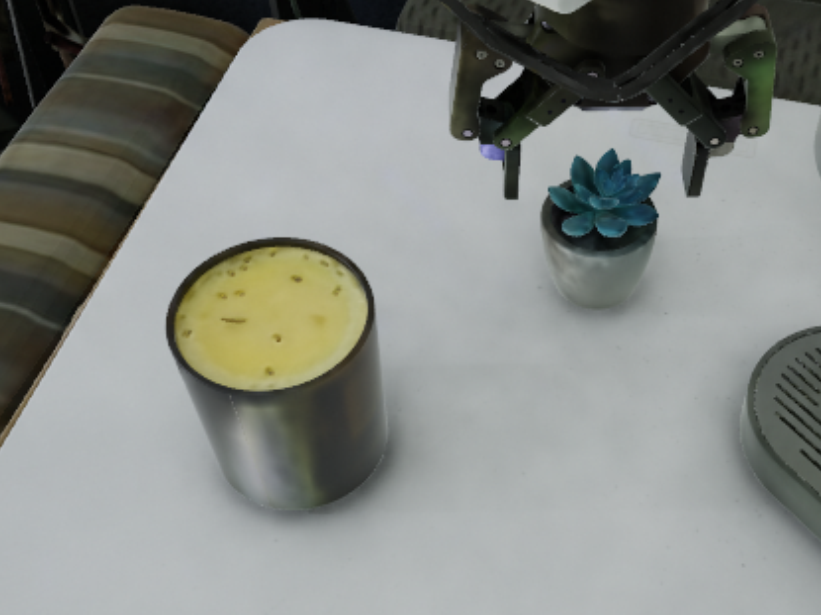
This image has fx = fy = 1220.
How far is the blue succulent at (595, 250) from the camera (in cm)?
65.3
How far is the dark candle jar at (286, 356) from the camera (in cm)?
56.8
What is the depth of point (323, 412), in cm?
52.4
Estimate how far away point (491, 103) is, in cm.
57.8
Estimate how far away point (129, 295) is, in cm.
66.1
